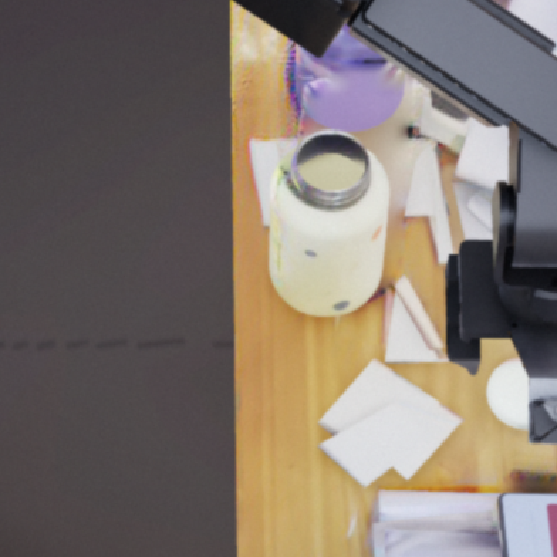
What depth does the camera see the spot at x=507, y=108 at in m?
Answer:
~1.32 metres.
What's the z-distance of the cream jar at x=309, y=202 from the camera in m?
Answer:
~1.48 metres.
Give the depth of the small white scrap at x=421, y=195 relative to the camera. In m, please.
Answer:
~1.63 metres.
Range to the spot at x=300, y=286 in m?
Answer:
~1.55 metres.
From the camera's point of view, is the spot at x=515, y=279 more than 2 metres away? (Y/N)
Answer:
N.
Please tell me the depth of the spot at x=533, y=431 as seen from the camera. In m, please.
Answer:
~1.38 metres.
